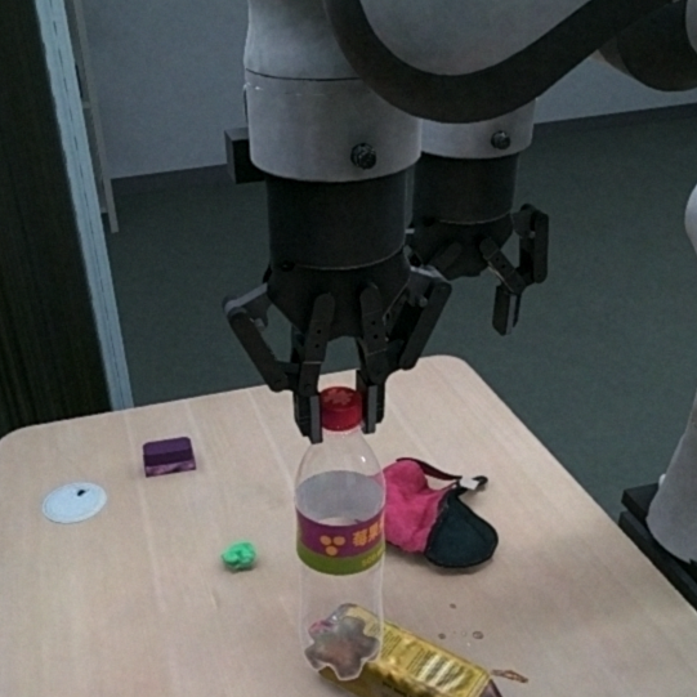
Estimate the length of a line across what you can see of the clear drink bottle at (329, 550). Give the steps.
Actual size ~ 6.1 cm
Opposite edges: (296, 550), (385, 550)
Size in the image = 385 - 296 = 89 px
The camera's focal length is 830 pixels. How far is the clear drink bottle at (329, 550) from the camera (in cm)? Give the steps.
Distance from the camera = focal length * actual size / size in the image = 830 * 6.1 / 89 = 56.9 cm
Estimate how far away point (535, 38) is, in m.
0.256
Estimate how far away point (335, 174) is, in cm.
39.3
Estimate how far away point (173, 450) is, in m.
1.034
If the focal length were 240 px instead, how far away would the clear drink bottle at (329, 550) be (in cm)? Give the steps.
Distance from the camera = focal length * actual size / size in the image = 240 * 6.1 / 89 = 16.4 cm
